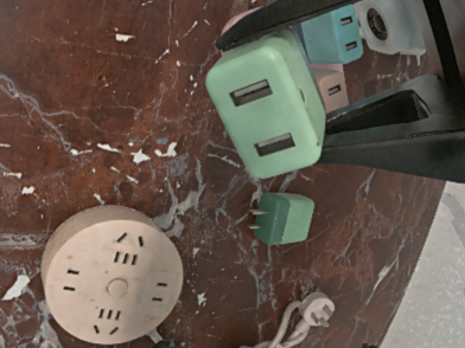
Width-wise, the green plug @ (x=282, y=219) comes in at 5 cm.
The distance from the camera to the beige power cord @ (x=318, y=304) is 37 cm.
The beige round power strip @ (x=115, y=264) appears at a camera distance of 22 cm.
